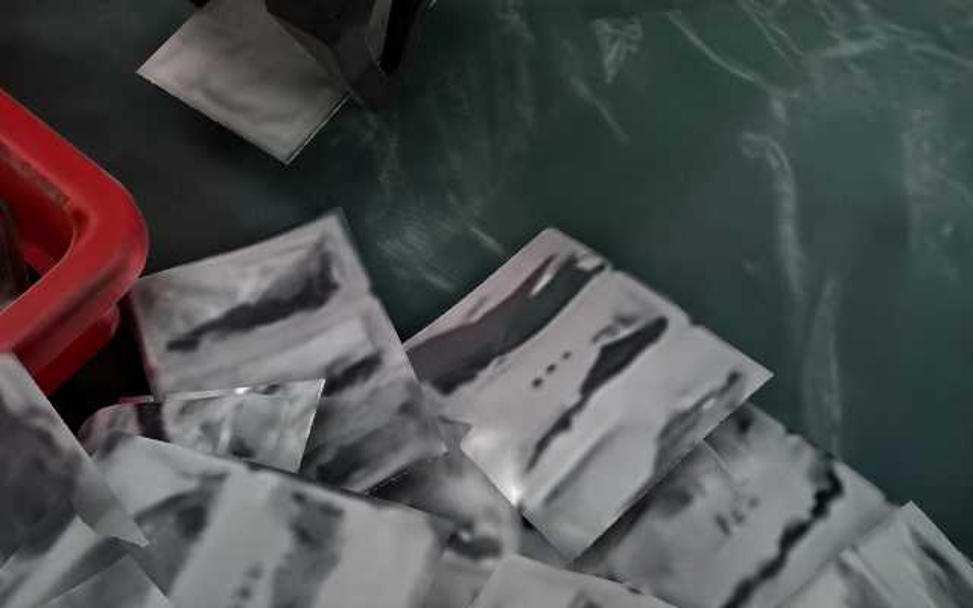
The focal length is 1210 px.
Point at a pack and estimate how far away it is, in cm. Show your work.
Pixel: (561, 402)
Edges: (476, 463), (659, 292)
Span in pixels = sqrt((659 - 476)^2 + (463 - 292)^2) = 250 px
Actual span ≈ 6.4 cm
Distance from the camera = focal length * actual span / span in pixels = 1210 * 6.4 / 250 = 31.0 cm
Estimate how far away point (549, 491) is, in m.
0.286
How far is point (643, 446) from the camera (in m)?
0.283
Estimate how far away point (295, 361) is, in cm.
31.7
